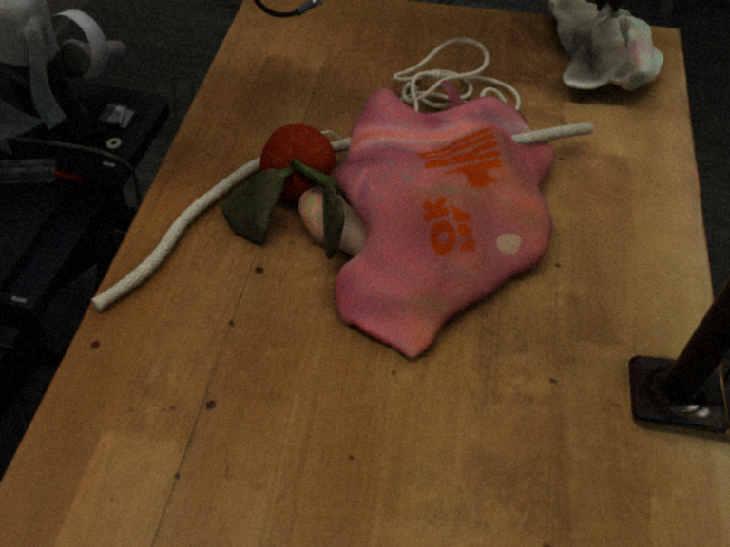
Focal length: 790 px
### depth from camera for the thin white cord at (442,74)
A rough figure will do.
38 inches

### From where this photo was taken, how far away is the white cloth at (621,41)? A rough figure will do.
37 inches

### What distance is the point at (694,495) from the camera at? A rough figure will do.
26 inches

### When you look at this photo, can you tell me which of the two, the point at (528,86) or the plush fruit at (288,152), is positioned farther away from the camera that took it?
the point at (528,86)

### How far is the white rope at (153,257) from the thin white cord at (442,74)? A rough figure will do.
17 inches

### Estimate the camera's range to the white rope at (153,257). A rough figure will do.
31 inches

